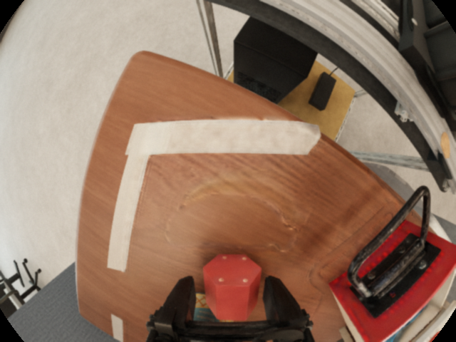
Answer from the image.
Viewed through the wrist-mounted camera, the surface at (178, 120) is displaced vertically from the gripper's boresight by 12 cm up.
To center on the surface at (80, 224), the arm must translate left.
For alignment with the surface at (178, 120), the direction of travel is left.
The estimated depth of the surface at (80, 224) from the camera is 14 cm.
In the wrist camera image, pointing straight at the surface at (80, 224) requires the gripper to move up.
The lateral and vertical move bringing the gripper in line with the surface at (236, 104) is 0 cm right and 13 cm up.
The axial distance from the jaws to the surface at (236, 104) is 2 cm.
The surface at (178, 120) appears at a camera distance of 12 cm.
